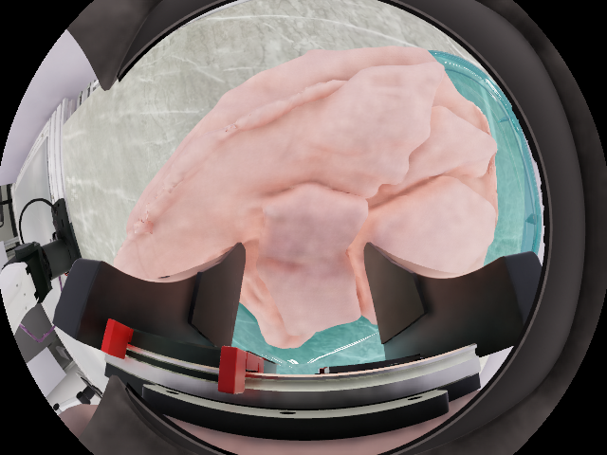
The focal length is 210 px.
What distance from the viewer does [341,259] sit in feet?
0.480

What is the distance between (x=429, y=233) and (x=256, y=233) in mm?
140

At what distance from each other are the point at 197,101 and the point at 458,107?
0.243 m

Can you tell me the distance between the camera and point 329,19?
148mm

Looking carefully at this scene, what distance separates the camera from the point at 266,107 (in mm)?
89

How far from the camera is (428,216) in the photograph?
140 millimetres

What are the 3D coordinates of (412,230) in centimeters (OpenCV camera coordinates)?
(8.2, 0.2, 14.6)

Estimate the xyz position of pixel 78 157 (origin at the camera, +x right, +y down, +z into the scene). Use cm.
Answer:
(-35.6, -11.0, 18.7)

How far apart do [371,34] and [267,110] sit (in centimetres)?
18.3

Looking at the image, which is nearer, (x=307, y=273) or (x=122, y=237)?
(x=307, y=273)

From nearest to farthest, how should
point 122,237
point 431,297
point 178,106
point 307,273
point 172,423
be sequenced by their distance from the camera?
point 172,423
point 431,297
point 307,273
point 178,106
point 122,237

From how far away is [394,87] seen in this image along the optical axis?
0.251 ft

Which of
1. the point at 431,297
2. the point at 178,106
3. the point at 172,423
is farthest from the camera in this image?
the point at 178,106

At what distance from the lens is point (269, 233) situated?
12.5 cm

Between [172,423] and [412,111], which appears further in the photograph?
[412,111]

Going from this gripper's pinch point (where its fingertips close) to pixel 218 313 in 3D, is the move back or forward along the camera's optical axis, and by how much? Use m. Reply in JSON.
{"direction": "back", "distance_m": 0.046}

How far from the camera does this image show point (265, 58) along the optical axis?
163 millimetres

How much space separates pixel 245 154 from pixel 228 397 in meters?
0.101

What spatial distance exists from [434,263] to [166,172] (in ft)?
0.710

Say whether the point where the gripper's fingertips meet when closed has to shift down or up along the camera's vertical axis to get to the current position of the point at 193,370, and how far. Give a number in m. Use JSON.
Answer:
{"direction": "down", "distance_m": 0.017}

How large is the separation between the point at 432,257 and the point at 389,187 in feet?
0.230

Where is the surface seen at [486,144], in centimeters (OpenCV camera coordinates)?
(14.2, -6.5, 11.4)

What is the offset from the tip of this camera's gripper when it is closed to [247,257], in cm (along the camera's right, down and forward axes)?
(-4.9, 1.7, 3.7)

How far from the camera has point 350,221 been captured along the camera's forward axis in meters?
0.120

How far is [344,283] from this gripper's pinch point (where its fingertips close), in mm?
44

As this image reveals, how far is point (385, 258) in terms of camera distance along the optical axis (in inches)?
4.24

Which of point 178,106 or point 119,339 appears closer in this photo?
point 119,339
